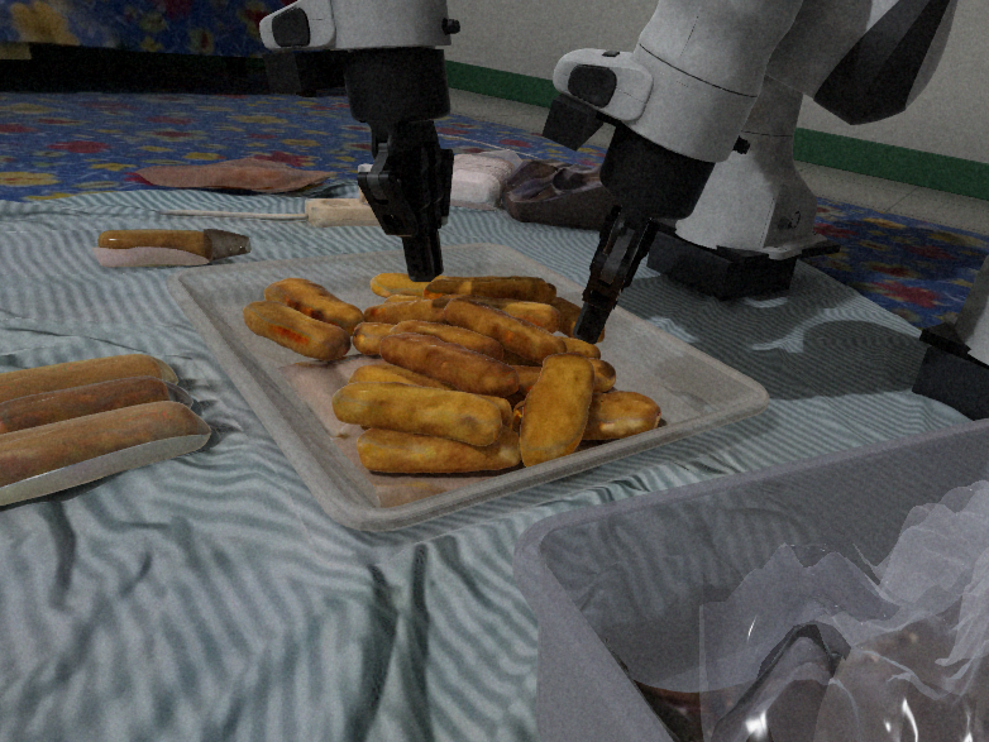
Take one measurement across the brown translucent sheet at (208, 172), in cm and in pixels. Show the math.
Physical size ≈ 28.5 cm
Endpoints: (141, 168), (324, 179)
Size in the image = √((324 − 141)² + (179 − 168)²) = 183 px
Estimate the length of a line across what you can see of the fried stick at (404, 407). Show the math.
Physical size ≈ 11.9 cm
Endpoints: (332, 395), (501, 424)
Size in the image = √((501 − 332)² + (424 − 395)²) = 171 px
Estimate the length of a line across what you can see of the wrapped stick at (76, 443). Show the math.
Physical size ≈ 4.2 cm
Endpoints: (71, 418), (85, 482)
Size in the image = √((85 − 71)² + (482 − 418)²) = 66 px
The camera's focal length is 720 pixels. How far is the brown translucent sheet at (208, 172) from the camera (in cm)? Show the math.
Distance = focal length × physical size ÷ size in the image = 720 × 28.5 ÷ 183 = 112.1 cm
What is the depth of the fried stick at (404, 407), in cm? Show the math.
Distance = focal length × physical size ÷ size in the image = 720 × 11.9 ÷ 171 = 50.1 cm
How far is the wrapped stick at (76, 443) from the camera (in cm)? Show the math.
Distance = focal length × physical size ÷ size in the image = 720 × 4.2 ÷ 66 = 45.8 cm
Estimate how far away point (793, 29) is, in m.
0.48
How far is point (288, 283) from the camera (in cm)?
69.9
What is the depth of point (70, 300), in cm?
67.6
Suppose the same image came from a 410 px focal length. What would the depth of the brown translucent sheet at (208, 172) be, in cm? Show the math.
Distance = focal length × physical size ÷ size in the image = 410 × 28.5 ÷ 183 = 63.9 cm
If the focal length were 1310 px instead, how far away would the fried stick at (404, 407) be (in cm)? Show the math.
Distance = focal length × physical size ÷ size in the image = 1310 × 11.9 ÷ 171 = 91.2 cm
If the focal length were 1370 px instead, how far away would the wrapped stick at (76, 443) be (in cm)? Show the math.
Distance = focal length × physical size ÷ size in the image = 1370 × 4.2 ÷ 66 = 87.2 cm
